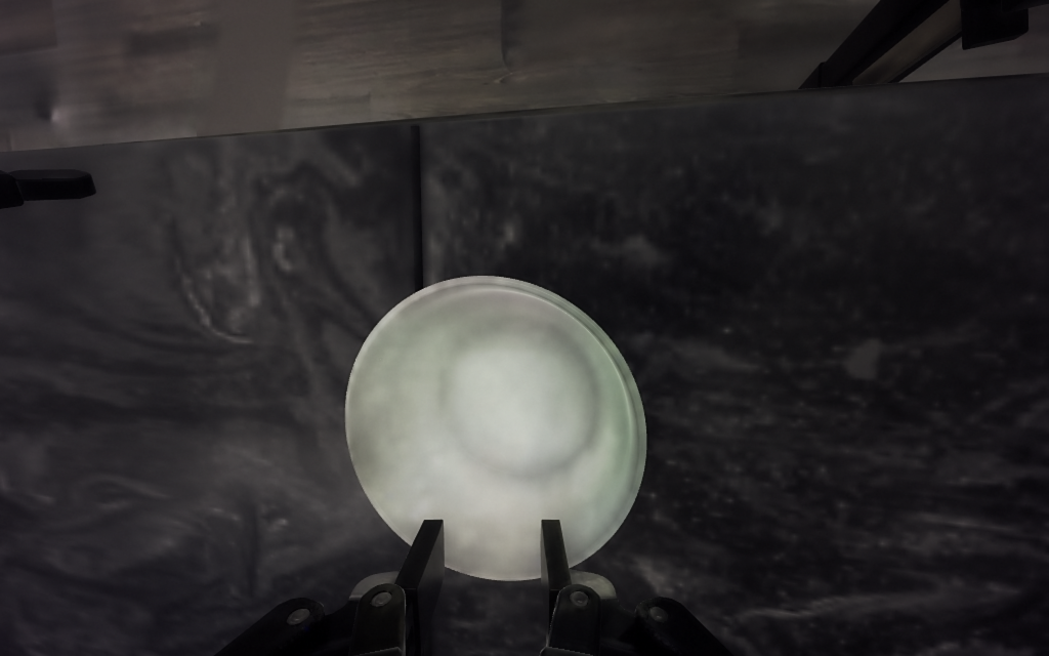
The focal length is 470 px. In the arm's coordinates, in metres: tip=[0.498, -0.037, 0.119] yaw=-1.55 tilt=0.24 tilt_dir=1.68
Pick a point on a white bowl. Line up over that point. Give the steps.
White bowl: at (488, 370)
Spot straight below the gripper: (529, 473)
Error right in the image ≈ -0.020 m
Error up in the image ≈ 0.048 m
Image right, in the arm's axes = (cos(yaw), sin(yaw)) = (cos(-1.55), sin(-1.55)) = (0.021, -1.000)
Image up, in the arm's axes = (-sin(yaw), cos(yaw)) = (1.000, 0.021)
Move = error right · image right + error up · image up = -0.020 · (0.021, -1.000) + 0.048 · (1.000, 0.021) = (0.048, 0.021) m
Target = tip + move = (0.498, -0.037) + (0.048, 0.021) = (0.546, -0.016) m
Distance to move = √(0.048² + 0.021²) = 0.052 m
Lined up already (within 0.02 m)? 0.052 ≥ 0.02, so no
